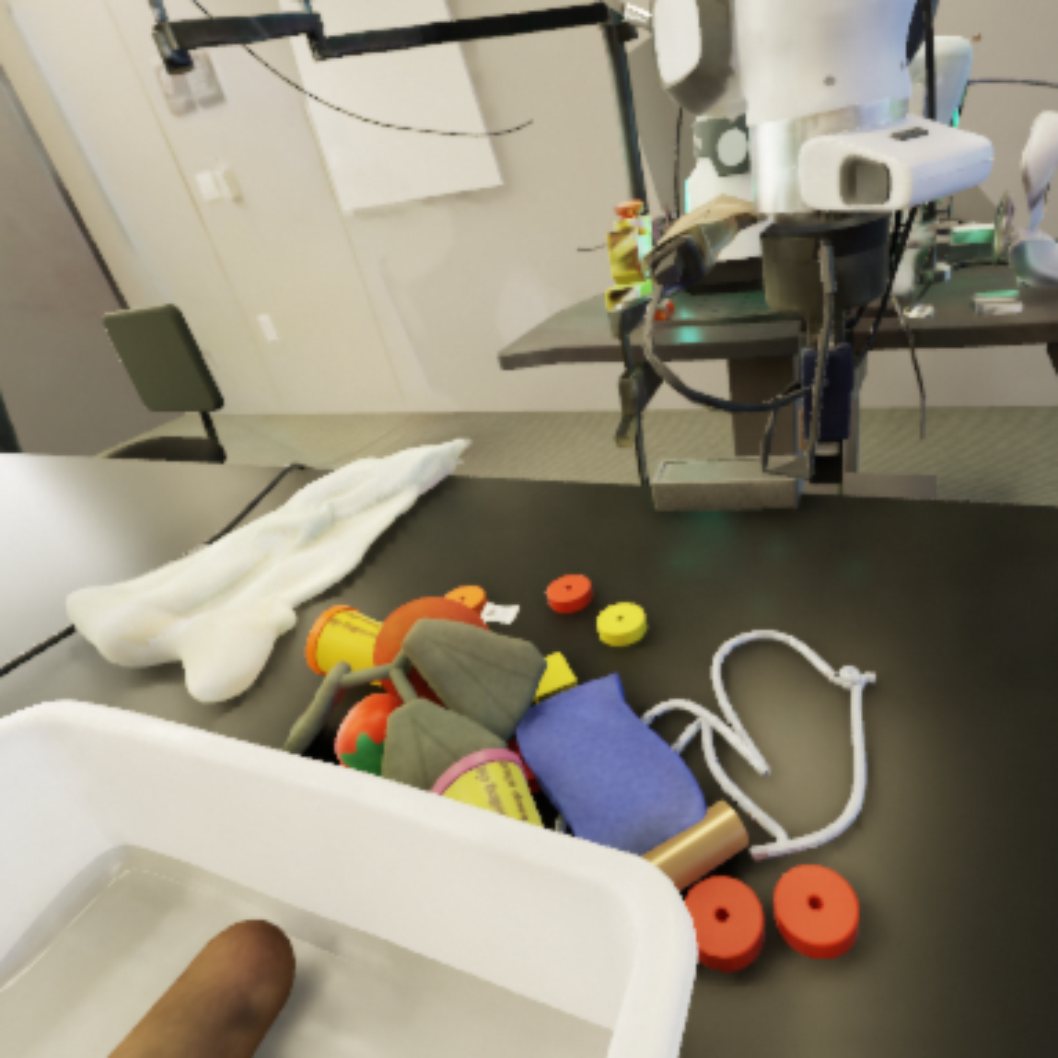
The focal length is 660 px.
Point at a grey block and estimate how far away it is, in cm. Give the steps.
Pixel: (716, 482)
Edges: (651, 483), (800, 483)
Apparent size = 800 − 651 = 149 px
Physical size ≈ 12.7 cm
Distance = focal length × physical size ÷ apparent size = 660 × 12.7 ÷ 149 = 56.3 cm
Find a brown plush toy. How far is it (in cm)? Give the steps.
Pixel: (238, 993)
Edges: (177, 977), (256, 1047)
Apparent size = √((256 − 177)² + (1047 − 977)²) = 106 px
Physical size ≈ 4.1 cm
Distance = focal length × physical size ÷ apparent size = 660 × 4.1 ÷ 106 = 25.5 cm
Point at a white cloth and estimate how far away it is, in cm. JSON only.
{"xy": [283, 562], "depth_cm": 59.8}
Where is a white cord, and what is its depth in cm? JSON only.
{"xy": [733, 736], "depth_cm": 35.7}
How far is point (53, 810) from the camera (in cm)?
33.6
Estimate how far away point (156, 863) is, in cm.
34.9
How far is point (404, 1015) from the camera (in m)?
0.271
